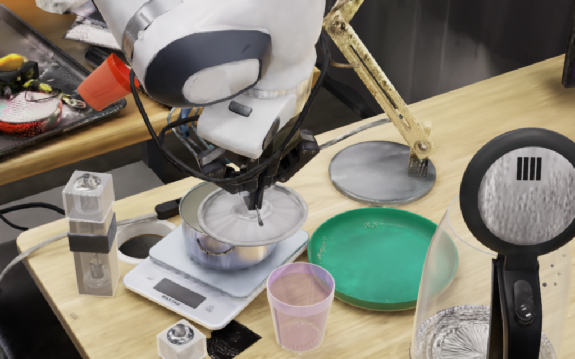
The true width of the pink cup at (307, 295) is 0.07 m.
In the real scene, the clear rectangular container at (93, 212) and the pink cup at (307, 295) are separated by 0.26 m, point to point.
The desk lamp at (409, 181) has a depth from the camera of 1.44 m.
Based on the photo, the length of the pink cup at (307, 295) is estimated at 0.10 m.
